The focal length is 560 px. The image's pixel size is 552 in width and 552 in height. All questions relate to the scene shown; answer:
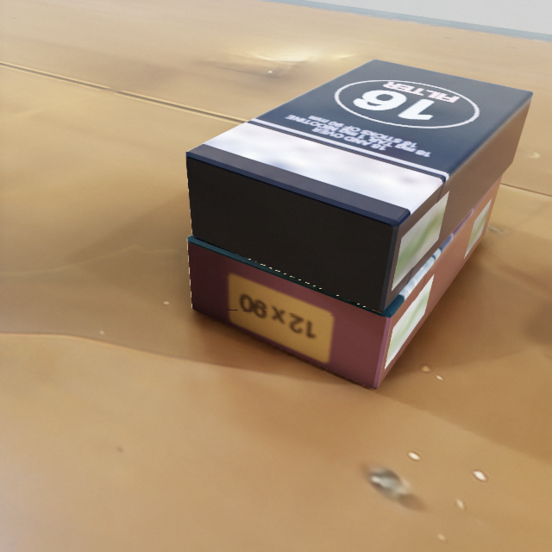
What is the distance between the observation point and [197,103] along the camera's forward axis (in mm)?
301

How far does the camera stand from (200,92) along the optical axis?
0.315 metres

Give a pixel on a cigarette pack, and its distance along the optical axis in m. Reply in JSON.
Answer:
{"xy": [404, 151], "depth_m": 0.136}

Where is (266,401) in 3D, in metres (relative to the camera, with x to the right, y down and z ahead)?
(-0.002, 0.030, 0.136)

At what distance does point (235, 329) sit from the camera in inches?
6.18

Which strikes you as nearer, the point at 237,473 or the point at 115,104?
the point at 237,473

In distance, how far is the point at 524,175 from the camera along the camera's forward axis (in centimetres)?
24.3

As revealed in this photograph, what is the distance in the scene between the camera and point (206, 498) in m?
0.115

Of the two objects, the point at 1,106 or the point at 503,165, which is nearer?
the point at 503,165

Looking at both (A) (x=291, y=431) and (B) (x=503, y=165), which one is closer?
(A) (x=291, y=431)

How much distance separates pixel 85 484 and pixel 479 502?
82 mm

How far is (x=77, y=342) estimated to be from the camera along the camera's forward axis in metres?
0.151

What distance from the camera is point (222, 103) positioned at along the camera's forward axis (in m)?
0.303

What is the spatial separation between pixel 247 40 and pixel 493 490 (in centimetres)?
36.9

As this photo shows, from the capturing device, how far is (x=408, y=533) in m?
0.110

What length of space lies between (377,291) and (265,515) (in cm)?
5.1

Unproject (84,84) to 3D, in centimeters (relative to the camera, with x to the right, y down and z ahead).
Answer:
(-10.9, -10.9, 32.0)

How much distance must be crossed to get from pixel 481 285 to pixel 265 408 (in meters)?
0.085
